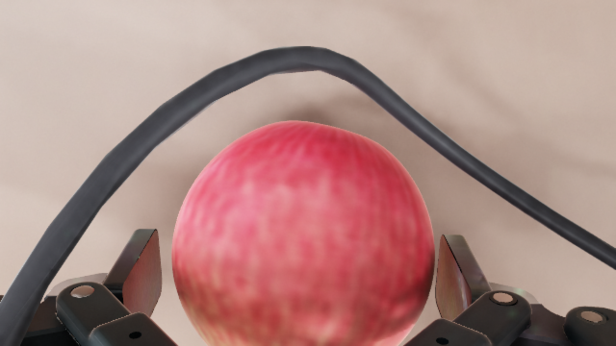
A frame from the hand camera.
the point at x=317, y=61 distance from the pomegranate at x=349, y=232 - 45 millimeters
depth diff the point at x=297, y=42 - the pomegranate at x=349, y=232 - 52 millimeters
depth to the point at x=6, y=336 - 87 millimeters
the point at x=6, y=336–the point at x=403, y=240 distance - 100 millimeters
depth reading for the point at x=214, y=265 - 155 millimeters
